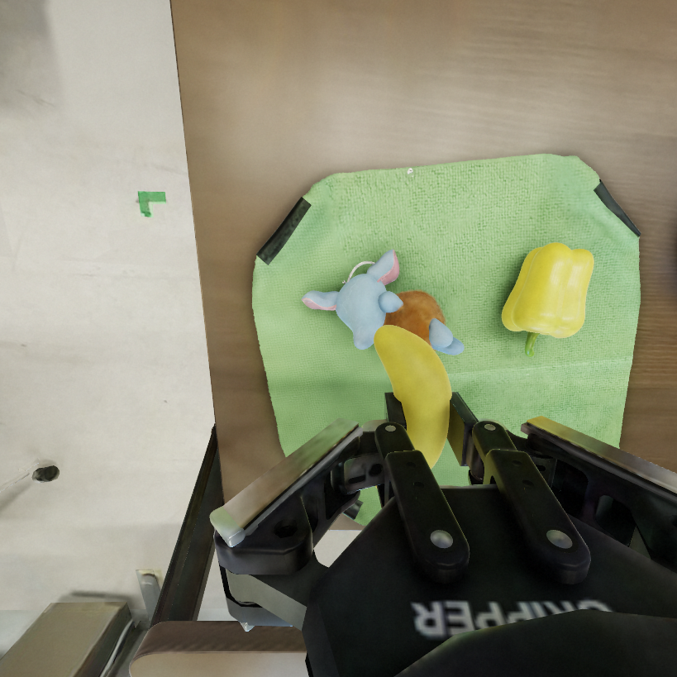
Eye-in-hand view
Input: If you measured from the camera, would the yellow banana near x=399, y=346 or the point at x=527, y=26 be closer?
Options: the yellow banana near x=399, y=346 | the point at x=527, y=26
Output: the yellow banana near x=399, y=346
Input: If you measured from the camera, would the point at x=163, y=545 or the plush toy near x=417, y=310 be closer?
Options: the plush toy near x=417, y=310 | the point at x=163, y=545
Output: the plush toy near x=417, y=310
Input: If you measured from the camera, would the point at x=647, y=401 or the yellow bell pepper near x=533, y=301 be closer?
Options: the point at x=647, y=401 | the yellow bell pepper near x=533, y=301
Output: the yellow bell pepper near x=533, y=301
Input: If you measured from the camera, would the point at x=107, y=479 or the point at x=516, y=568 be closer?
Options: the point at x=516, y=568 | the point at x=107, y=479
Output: the point at x=516, y=568
